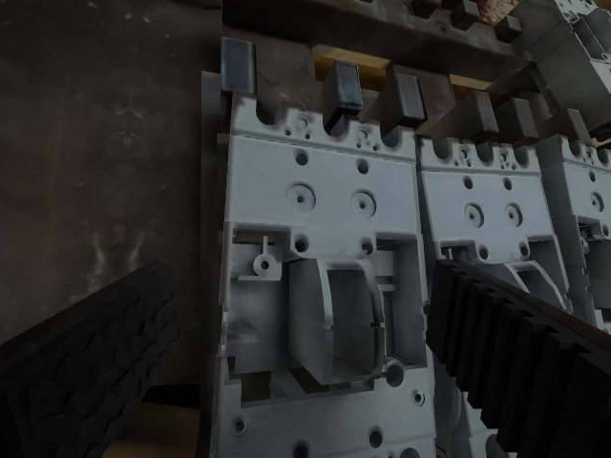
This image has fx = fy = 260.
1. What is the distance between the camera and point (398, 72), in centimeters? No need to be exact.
22 cm.
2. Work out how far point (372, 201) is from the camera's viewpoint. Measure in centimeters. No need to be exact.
10 cm.
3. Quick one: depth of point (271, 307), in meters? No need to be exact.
0.11 m.
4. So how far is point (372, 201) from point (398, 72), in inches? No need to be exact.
7 in.
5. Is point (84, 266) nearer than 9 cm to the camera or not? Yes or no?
No.
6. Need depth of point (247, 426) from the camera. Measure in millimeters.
71 mm.
